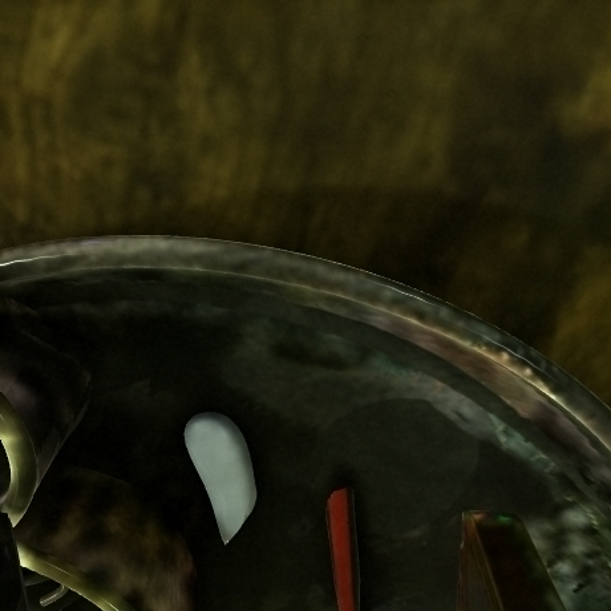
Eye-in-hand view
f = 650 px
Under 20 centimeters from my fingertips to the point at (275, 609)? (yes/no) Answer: Yes
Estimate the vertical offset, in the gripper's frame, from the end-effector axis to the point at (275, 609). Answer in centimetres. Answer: Down 10.7 centimeters
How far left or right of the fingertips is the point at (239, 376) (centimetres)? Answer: Left 1.4 centimeters
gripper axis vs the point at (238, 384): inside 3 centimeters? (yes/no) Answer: Yes
